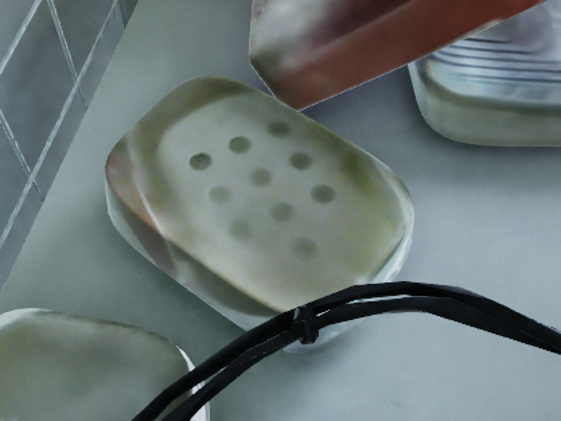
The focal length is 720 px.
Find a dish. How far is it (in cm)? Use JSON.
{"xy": [219, 198], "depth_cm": 30.0}
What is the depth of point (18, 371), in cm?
26.3
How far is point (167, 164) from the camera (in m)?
0.31
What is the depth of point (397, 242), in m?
0.28
